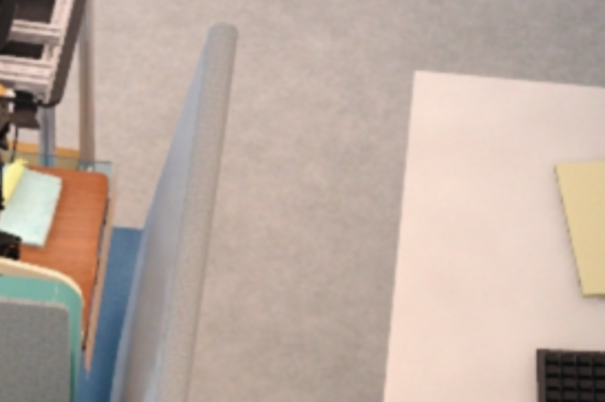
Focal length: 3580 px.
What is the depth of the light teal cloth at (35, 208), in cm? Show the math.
Physical span ≈ 6.1 cm
Edges: (8, 199), (52, 215)
Apparent span = sqrt((52 - 8)^2 + (215 - 199)^2) = 47 px
Depth = focal length * physical span / apparent span = 3580 * 6.1 / 47 = 464.6 cm
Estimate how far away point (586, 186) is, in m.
4.48
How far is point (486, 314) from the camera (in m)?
4.36
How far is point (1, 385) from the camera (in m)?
4.23
